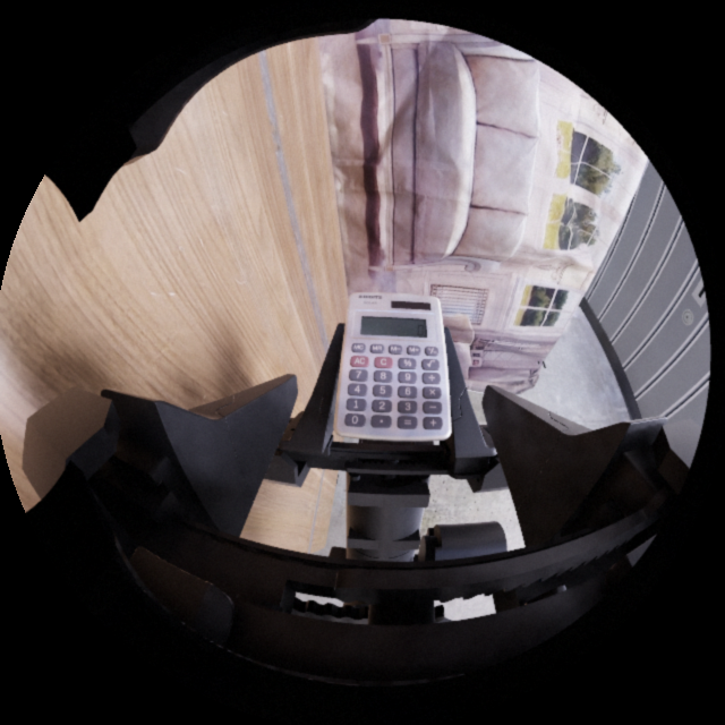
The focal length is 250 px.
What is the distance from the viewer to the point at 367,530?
140mm

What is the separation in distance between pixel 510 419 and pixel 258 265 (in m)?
0.285

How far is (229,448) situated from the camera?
63 mm

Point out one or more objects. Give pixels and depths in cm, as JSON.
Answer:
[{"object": "calculator", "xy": [384, 397], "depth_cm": 12.2}]

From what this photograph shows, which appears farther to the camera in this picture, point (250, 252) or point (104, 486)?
point (250, 252)

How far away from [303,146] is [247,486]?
0.459 metres

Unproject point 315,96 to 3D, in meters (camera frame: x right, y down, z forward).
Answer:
(-0.088, -0.497, 0.283)

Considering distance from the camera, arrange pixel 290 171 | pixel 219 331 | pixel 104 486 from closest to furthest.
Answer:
pixel 104 486, pixel 219 331, pixel 290 171

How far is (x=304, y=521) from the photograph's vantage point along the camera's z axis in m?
0.475

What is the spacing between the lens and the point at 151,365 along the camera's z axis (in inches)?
5.22

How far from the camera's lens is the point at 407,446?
159 millimetres

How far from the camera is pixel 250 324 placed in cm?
26.4

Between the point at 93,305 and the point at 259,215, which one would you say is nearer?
the point at 93,305

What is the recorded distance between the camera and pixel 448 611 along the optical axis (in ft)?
1.683

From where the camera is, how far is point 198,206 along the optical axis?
14.9cm

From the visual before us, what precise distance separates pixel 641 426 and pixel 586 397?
1427mm

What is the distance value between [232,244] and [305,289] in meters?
0.215

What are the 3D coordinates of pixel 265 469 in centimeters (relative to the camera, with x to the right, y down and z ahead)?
(-3.6, 4.0, 8.4)
